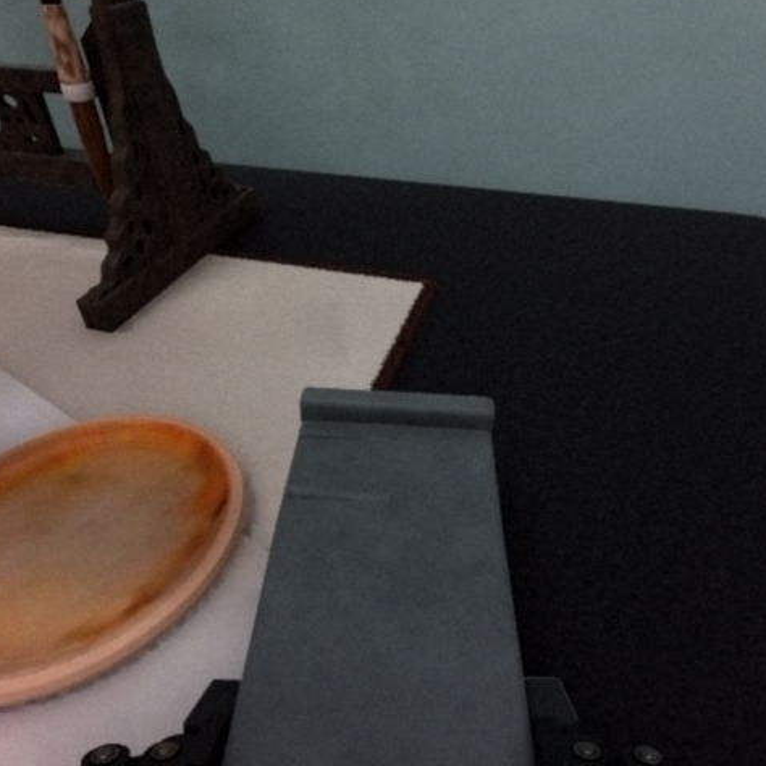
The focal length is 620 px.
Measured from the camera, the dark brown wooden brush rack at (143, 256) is 31.0 cm away.
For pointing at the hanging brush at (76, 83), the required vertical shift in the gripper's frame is up.
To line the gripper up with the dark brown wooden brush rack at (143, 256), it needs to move 13.1 cm to the left.
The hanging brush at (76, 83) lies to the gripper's left.
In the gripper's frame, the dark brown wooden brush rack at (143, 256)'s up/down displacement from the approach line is 12.5 cm up.
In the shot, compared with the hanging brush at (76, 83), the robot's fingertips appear lower.
